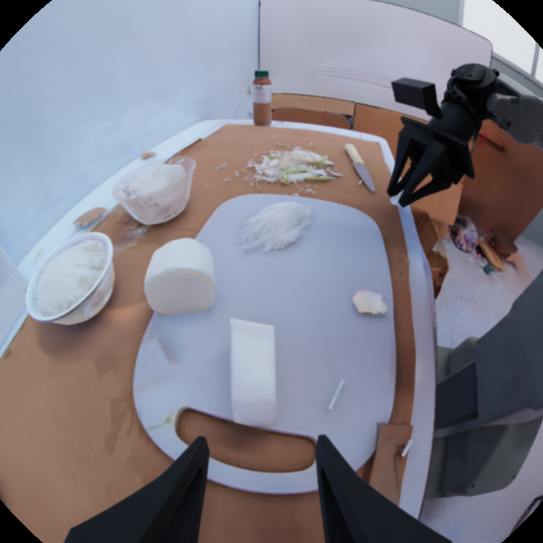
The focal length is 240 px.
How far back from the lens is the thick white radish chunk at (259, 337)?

Approx. 5.1 in

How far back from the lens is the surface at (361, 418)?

Approx. 5.5 in

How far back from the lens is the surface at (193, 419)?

Approx. 5.7 in

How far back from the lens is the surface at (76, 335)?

Approx. 7.2 in

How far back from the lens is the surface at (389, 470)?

Approx. 4.3 in

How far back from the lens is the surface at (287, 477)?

Approx. 4.5 in

